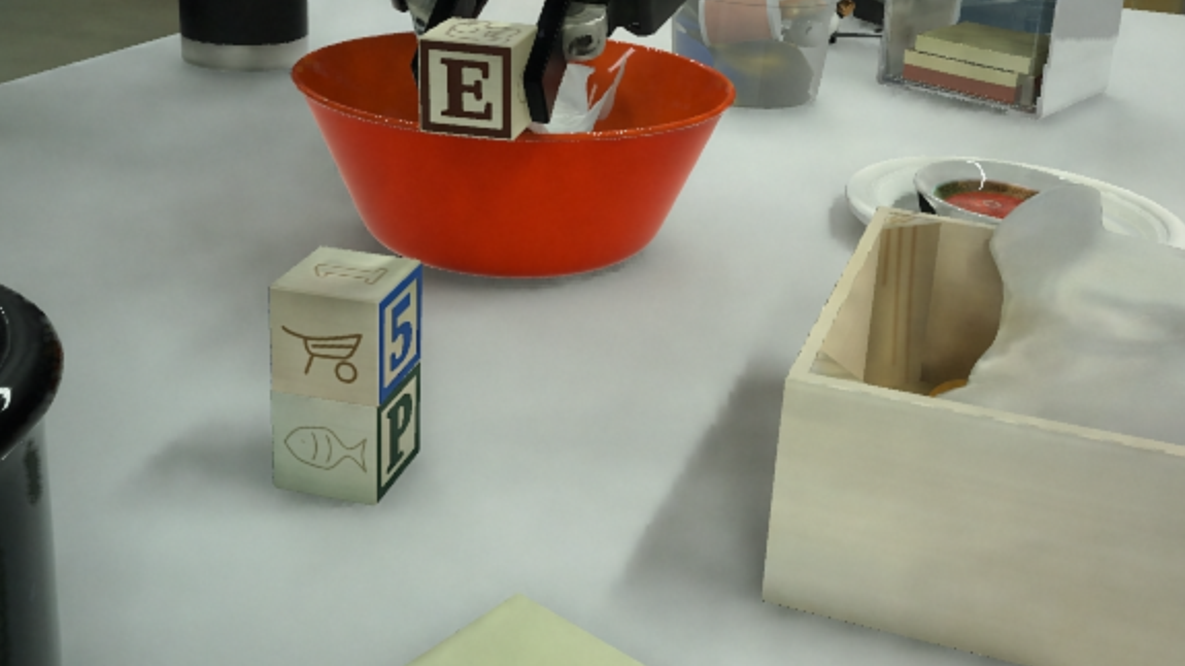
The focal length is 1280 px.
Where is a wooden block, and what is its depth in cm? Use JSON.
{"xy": [460, 93], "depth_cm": 38.2}
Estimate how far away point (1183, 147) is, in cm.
74.9
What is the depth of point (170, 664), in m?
0.275
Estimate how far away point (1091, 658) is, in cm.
28.9
